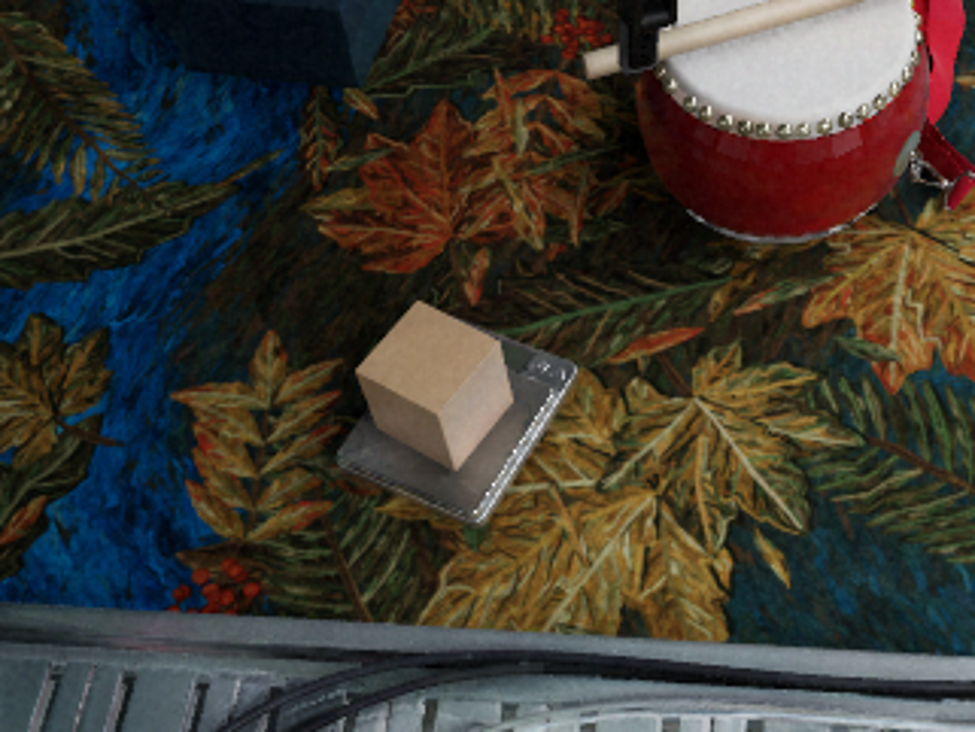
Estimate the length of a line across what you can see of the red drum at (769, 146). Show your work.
Actual span ≈ 17.0 cm
Opposite edges: (659, 179), (928, 99)
Span in the image = √((928 - 659)² + (179 - 99)²) = 281 px
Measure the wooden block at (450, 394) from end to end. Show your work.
Actual span ≈ 8.3 cm
Opposite edges: (382, 339), (491, 428)
Span in the image = √((491 - 382)² + (428 - 339)²) = 141 px
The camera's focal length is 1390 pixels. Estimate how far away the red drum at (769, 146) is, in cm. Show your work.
Depth = focal length × actual span / span in the image = 1390 × 17.0 / 281 = 84.1 cm
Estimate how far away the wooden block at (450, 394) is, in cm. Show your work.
Depth = focal length × actual span / span in the image = 1390 × 8.3 / 141 = 81.8 cm
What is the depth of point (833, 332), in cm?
86.3
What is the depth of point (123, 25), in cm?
106.6
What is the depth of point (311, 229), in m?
0.954
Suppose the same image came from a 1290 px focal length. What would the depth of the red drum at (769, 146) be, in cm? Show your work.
Depth = focal length × actual span / span in the image = 1290 × 17.0 / 281 = 78.0 cm
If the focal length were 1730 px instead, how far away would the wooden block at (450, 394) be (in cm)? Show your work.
Depth = focal length × actual span / span in the image = 1730 × 8.3 / 141 = 101.8 cm
